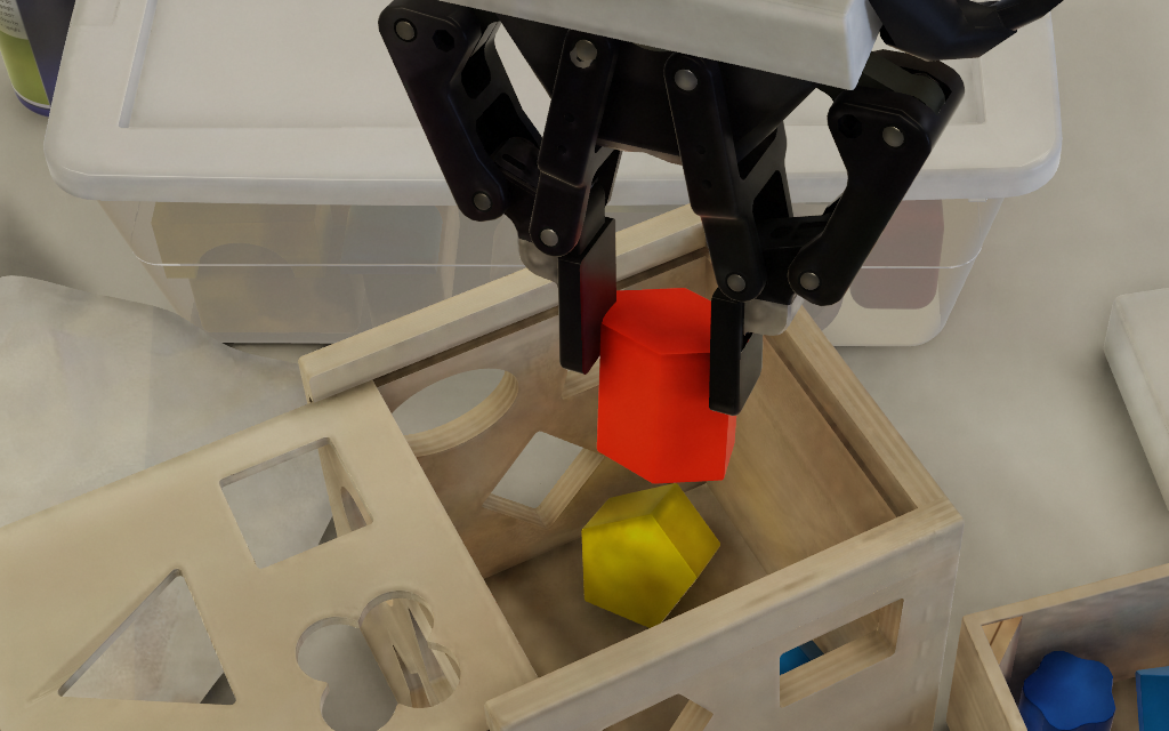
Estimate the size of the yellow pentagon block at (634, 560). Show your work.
Physical size: about 4.6 cm
Endpoints: (597, 606), (686, 496)
Size in pixels = sqrt((686 - 597)^2 + (606 - 496)^2) = 141 px
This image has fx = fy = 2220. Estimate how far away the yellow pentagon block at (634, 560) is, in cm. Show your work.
Distance = focal length * physical size / size in pixels = 2220 * 4.6 / 141 = 72.4 cm
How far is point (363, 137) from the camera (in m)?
0.73
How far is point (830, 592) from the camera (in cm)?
59.2
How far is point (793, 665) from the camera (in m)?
0.69
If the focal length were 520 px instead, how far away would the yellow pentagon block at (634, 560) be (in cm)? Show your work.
Distance = focal length * physical size / size in pixels = 520 * 4.6 / 141 = 17.0 cm
